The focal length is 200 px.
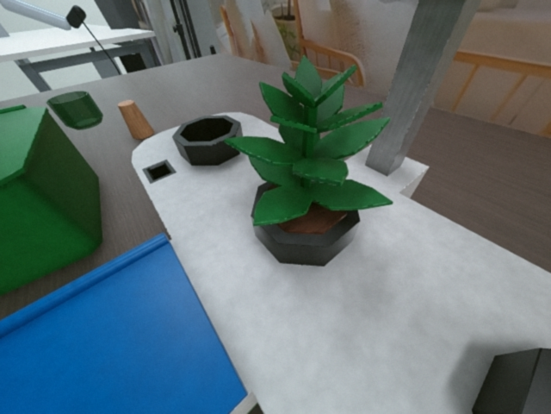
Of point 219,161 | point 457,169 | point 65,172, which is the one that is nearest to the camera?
point 219,161

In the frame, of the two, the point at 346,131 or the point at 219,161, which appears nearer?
the point at 346,131

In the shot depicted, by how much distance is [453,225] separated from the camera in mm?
96

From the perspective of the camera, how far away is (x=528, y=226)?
0.551ft

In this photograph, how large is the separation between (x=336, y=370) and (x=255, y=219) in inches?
2.11

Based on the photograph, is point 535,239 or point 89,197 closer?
point 535,239

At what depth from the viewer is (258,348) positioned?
0.222ft

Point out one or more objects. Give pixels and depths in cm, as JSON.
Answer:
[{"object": "octagonal black holder", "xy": [210, 147], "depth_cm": 13.0}, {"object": "potted plant", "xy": [317, 205], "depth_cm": 8.6}, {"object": "wooden plug", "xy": [132, 113], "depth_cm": 28.8}]

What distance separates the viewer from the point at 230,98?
1.347 feet

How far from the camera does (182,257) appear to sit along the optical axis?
0.093 meters

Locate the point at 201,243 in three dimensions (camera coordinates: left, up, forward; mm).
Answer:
(36, -18, 98)

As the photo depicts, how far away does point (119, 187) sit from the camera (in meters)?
0.234

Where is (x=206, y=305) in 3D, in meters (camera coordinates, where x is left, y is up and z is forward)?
(0.027, -0.038, 0.078)

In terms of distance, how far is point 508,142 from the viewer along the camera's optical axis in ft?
0.823

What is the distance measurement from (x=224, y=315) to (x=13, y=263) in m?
0.181

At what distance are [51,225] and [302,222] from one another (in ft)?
0.591

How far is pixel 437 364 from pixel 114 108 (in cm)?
57.4

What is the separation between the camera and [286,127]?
3.08 inches
